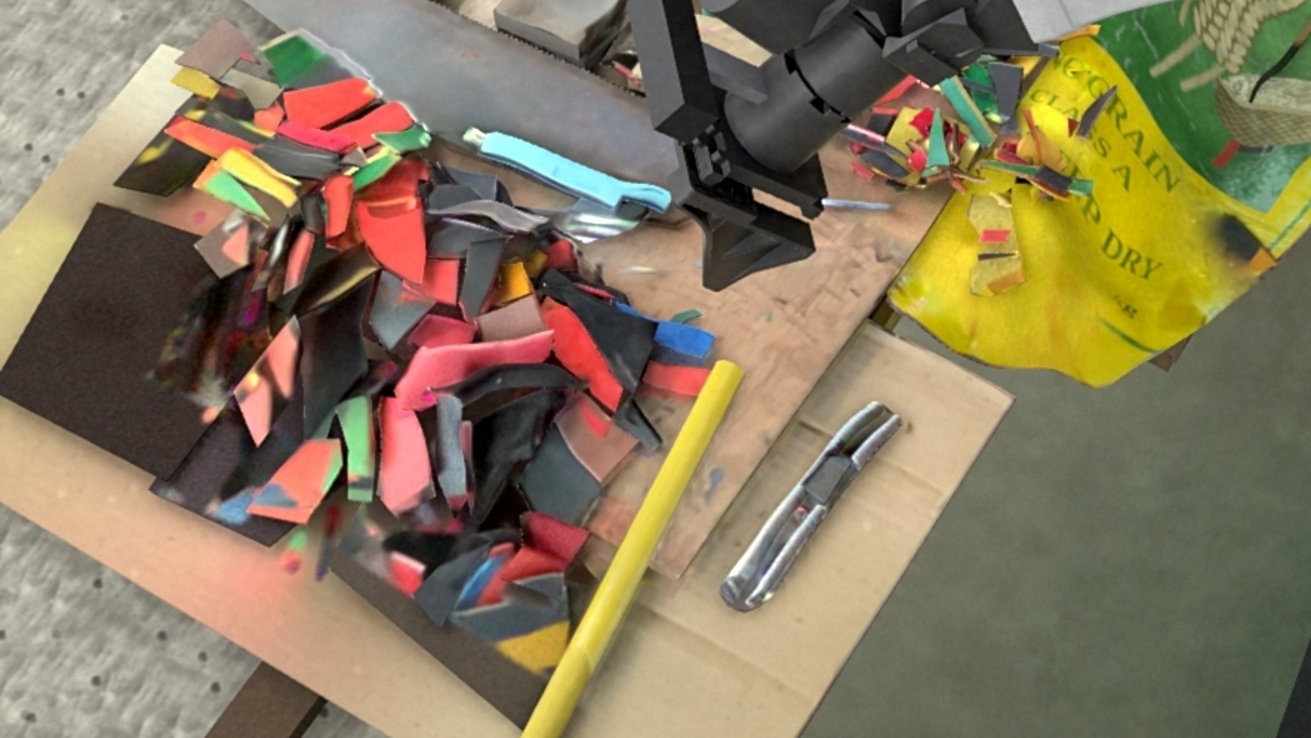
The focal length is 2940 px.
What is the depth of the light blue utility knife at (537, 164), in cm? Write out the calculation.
Physical size ≈ 13.8 cm
Edge pixels: (463, 139), (666, 209)
Size in pixels = √((666 - 463)² + (209 - 139)²) = 215 px
Distance from the camera = focal length × physical size / size in pixels = 2940 × 13.8 / 215 = 188.7 cm
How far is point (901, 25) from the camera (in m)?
1.56
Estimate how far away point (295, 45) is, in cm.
190.0
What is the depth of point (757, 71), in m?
1.60
